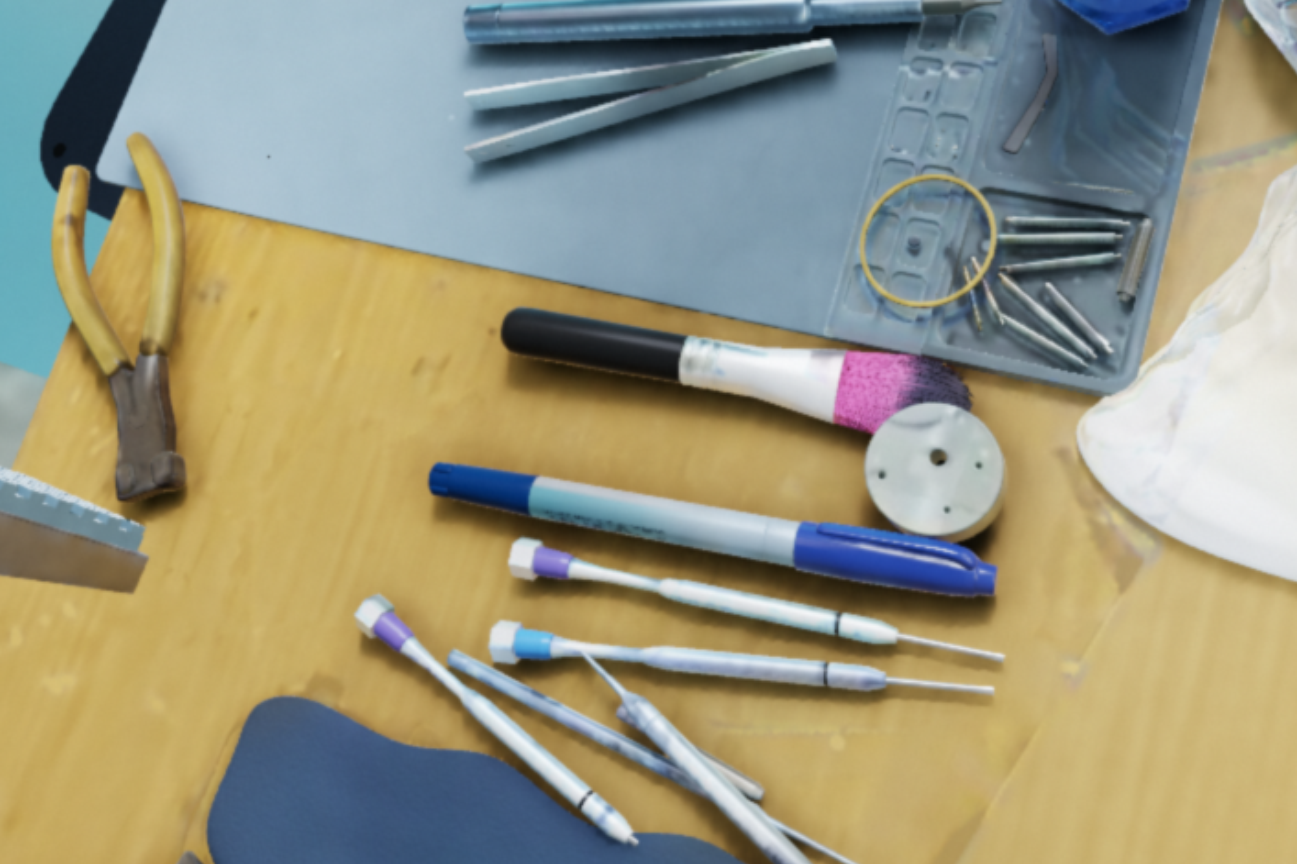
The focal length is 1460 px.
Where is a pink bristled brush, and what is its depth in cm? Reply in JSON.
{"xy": [798, 386], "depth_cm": 33.4}
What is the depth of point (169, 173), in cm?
43.2
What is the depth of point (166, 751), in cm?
37.5
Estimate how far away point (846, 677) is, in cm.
31.3
